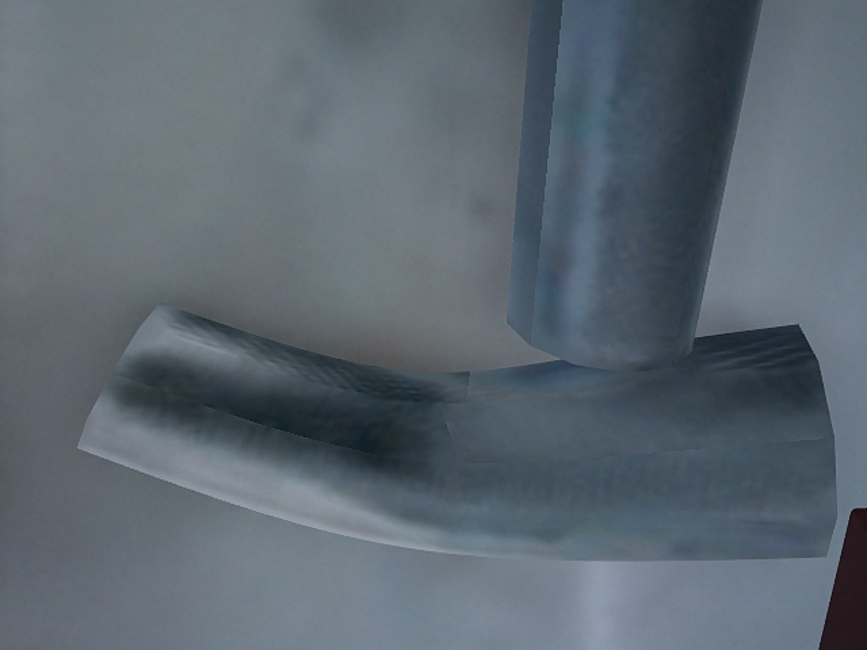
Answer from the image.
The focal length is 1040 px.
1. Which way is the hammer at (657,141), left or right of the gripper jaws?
That's right.
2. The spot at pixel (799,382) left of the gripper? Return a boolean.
False
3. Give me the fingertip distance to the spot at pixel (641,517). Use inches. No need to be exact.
It measures 3 inches.
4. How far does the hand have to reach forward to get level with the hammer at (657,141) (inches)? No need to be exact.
2 inches along the approach axis.
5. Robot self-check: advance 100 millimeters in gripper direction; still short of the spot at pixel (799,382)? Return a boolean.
False
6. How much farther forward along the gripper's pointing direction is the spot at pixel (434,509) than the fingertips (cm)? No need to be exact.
5 centimeters from the fingertips.
